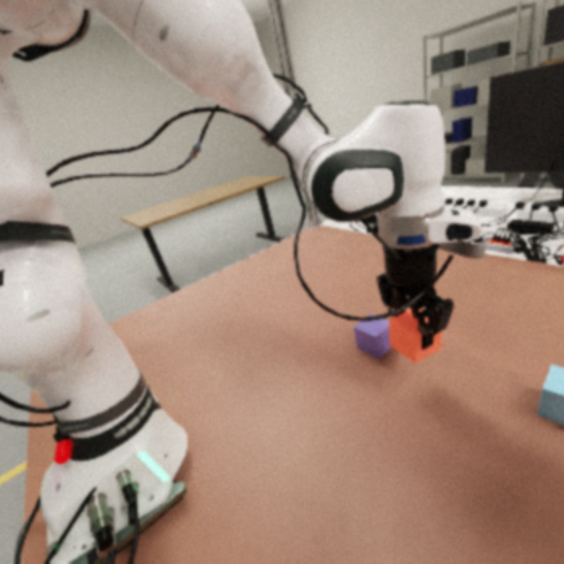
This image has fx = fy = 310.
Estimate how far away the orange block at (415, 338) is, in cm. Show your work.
Real size ≈ 9.1 cm
Edges: (389, 320), (435, 352)
Apparent size = √((435 - 389)² + (352 - 320)²) = 56 px
Depth = focal length · real size / apparent size = 310 · 9.1 / 56 = 50.4 cm
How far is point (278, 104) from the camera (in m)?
0.42
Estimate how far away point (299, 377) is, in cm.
66.4
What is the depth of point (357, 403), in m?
0.58
